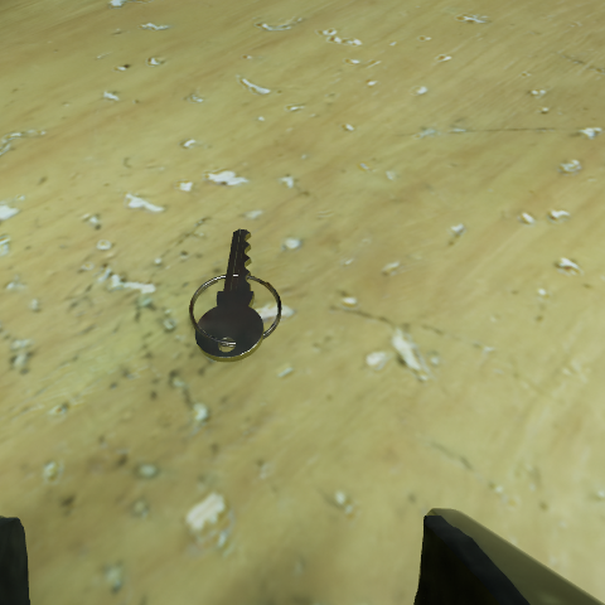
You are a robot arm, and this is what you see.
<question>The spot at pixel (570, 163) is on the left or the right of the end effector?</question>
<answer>Right, no doubt.</answer>
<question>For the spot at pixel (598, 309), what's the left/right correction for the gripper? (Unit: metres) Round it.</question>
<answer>0.08 metres right.</answer>
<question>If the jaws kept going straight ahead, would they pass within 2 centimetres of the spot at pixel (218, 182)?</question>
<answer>no</answer>
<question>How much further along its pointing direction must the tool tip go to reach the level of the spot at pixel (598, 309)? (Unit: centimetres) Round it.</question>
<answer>Roughly 9 centimetres ahead of the tips.</answer>
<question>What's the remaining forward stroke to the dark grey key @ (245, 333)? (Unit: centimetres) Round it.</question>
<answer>8 centimetres in the pointing direction.</answer>
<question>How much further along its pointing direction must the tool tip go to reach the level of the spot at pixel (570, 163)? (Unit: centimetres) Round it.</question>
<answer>About 13 centimetres.</answer>
